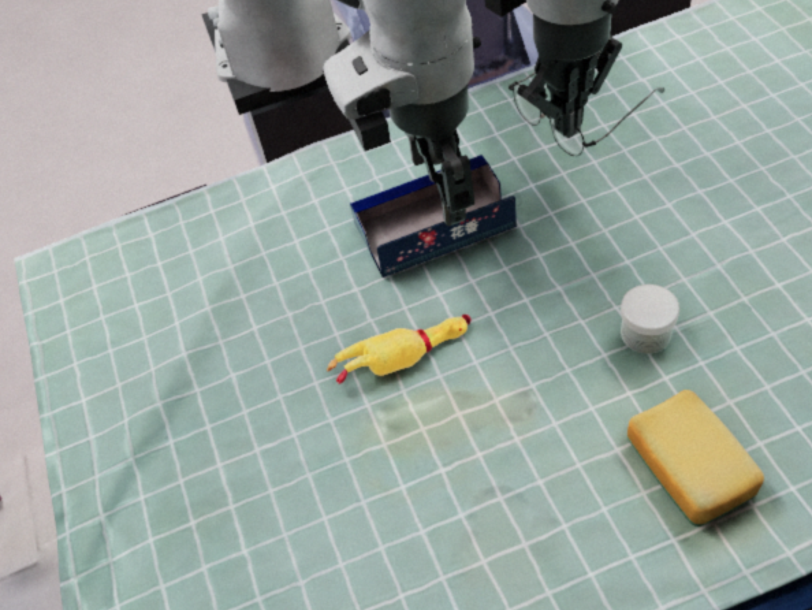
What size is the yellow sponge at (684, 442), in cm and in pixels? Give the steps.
Real size ~ 10.8 cm
Edges: (656, 405), (733, 508)
Size in pixels = sqrt((733 - 656)**2 + (508 - 405)**2) = 129 px
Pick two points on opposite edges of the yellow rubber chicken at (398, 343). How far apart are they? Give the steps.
Real size ~ 4.0 cm
Edges: (394, 329), (406, 367)
Size in pixels = sqrt((406 - 394)**2 + (367 - 329)**2) = 40 px
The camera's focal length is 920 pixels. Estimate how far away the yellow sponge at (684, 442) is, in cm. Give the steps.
Distance from the camera = focal length * real size / size in pixels = 920 * 10.8 / 129 = 77.0 cm
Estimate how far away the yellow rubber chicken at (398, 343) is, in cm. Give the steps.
Distance from the camera = focal length * real size / size in pixels = 920 * 4.0 / 40 = 92.0 cm
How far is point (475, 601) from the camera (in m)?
0.790
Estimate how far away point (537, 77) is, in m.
0.933
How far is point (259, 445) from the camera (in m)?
0.912
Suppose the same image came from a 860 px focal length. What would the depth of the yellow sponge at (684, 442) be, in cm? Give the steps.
Distance from the camera = focal length * real size / size in pixels = 860 * 10.8 / 129 = 72.0 cm
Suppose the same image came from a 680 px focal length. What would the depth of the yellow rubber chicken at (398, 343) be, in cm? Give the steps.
Distance from the camera = focal length * real size / size in pixels = 680 * 4.0 / 40 = 68.0 cm
